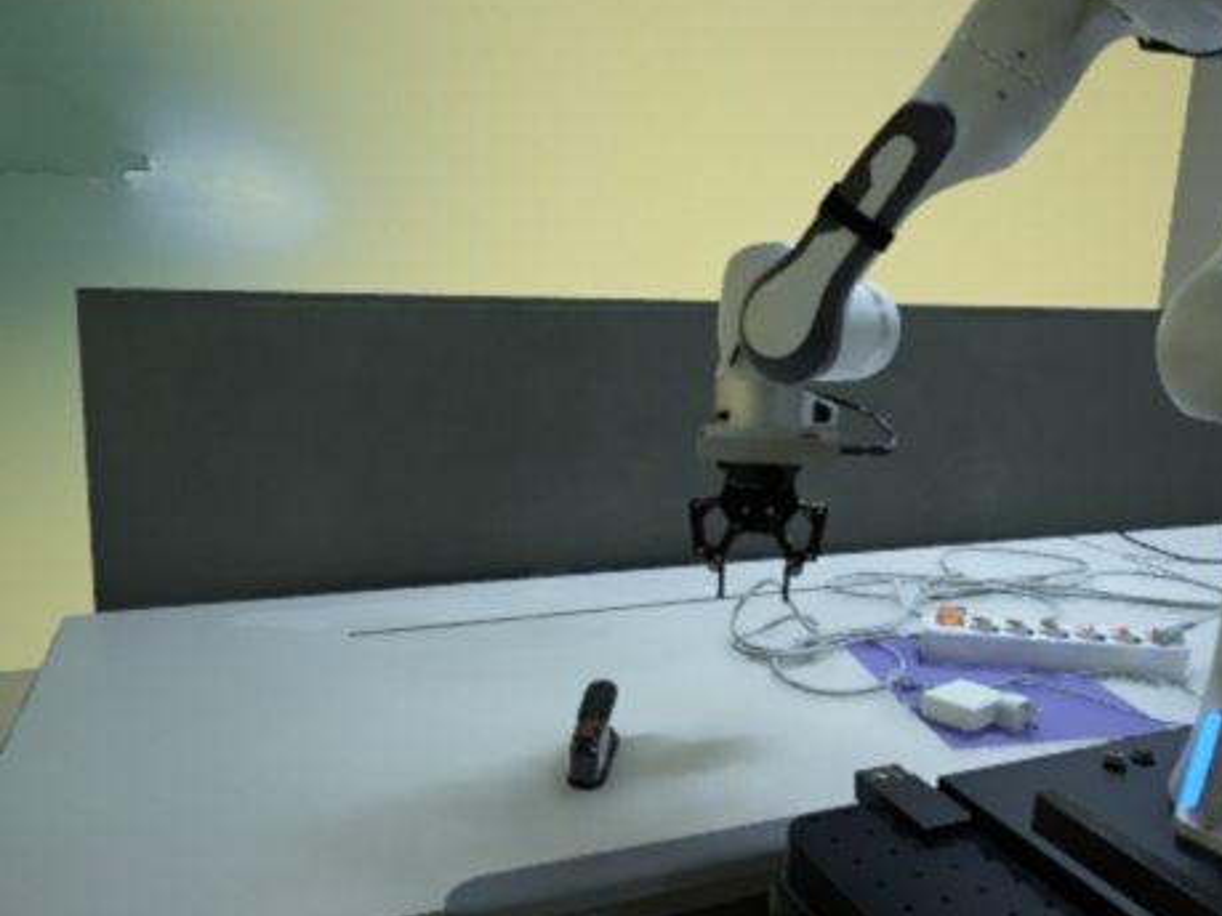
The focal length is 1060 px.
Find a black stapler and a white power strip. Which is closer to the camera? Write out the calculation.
Black stapler: at (597, 709), depth ≈ 98.9 cm
White power strip: at (1098, 643), depth ≈ 125.8 cm
Depths: 98.9 < 125.8
Closer to the camera: black stapler
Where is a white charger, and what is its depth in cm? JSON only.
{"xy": [1018, 714], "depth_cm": 109.3}
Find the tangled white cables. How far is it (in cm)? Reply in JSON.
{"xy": [792, 653], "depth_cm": 126.3}
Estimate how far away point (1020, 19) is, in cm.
81.9
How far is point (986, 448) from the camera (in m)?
1.808
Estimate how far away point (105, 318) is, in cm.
128.1
